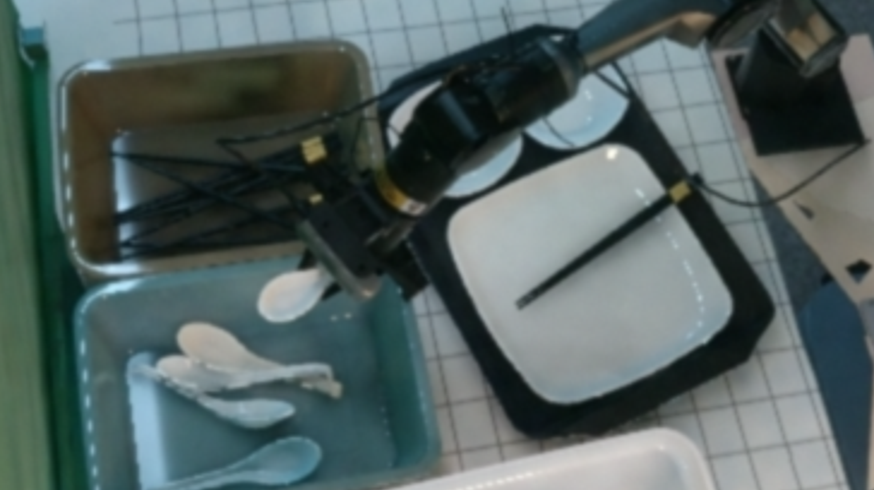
**Question:** What distance separates the spoon at column 296, row 299 from the camera? Report lengths in metres.
**Answer:** 1.3m

**Question:** What's the distance from my viewpoint to the white plate at column 596, row 306? Report lengths in metres.
**Answer:** 1.5m

